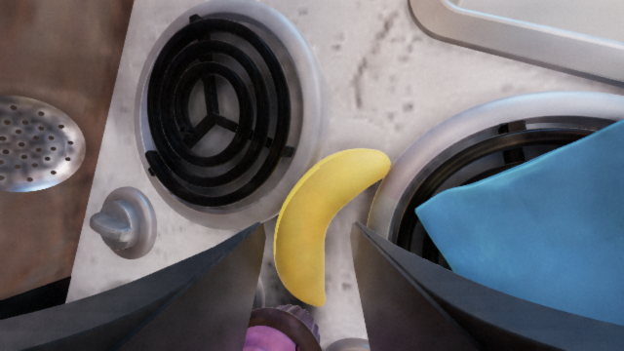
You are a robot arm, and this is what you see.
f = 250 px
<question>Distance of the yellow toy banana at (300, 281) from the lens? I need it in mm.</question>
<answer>115 mm.</answer>
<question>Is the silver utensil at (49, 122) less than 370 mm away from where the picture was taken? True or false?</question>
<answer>True.</answer>
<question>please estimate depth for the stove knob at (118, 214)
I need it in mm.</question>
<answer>173 mm.</answer>
